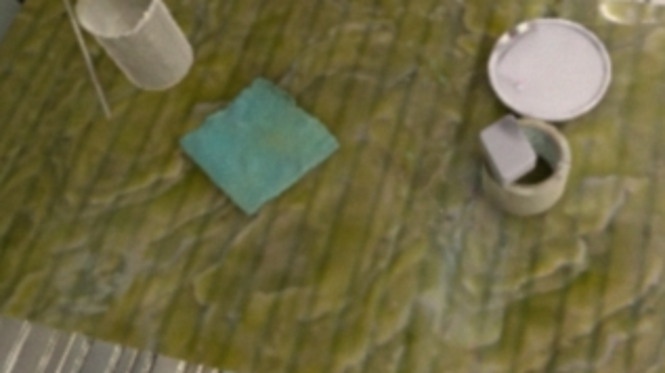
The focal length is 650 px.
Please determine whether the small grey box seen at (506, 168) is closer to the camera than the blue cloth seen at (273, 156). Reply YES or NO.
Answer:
YES
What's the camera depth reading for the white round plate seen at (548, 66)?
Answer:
~811 millimeters
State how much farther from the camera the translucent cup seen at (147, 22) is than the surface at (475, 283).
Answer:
~119 millimeters
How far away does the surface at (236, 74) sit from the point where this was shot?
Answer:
~915 millimeters
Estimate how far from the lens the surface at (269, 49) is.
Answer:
~924 millimeters
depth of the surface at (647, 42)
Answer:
~810 millimeters
